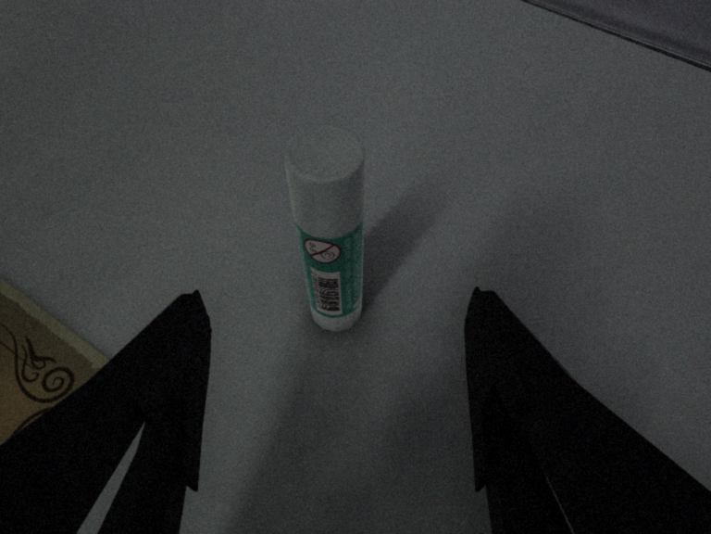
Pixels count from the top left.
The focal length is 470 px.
The estimated distance from the surface at column 274, row 475 to the glue stick located at column 330, row 202 is 4in.
Taking depth into account, the surface at column 522, row 219 and the surface at column 521, row 36 are 5in apart.
Seen from the camera, the surface at column 644, row 153 lies at a depth of 9in.
Between the surface at column 449, row 331 and the glue stick located at column 330, row 202, the greater distance from the camera belongs to the surface at column 449, row 331.
The camera is separated from the surface at column 513, row 506 by 4in.
The picture puts the surface at column 521, row 36 at a depth of 11in.
The distance from the camera to the surface at column 274, row 475 is 6in.
Comparing the surface at column 395, row 387 with the surface at column 522, row 219, the object at greater depth is the surface at column 522, row 219.
